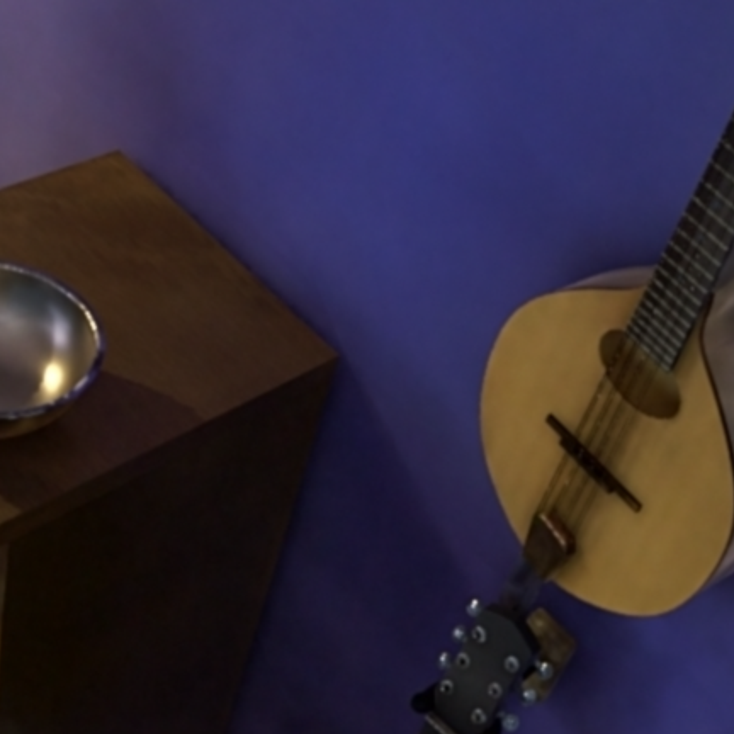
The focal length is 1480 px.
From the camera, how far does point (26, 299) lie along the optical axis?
141.6 cm

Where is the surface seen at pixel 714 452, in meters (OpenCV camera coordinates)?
(0.251, 0.061, 1.054)

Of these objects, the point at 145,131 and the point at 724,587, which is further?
the point at 145,131

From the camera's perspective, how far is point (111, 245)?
1.566m

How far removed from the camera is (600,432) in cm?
114.1

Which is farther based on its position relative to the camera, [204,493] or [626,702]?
[204,493]

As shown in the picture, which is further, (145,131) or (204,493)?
(145,131)

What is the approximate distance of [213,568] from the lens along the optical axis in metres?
1.653

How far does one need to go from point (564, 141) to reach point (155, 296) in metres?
0.499

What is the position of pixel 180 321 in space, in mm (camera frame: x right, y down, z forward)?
(-186, -44, 1511)

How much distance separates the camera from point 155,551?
1526 mm

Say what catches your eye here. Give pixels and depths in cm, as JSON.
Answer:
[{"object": "mandolin", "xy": [581, 406], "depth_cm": 115.0}]

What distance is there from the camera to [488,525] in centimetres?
147.3

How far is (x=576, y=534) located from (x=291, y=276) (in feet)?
1.621

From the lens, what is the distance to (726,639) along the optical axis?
1.289 meters

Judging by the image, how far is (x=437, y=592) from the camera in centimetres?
157.6

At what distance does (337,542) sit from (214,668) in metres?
0.295

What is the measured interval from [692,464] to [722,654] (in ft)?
0.995
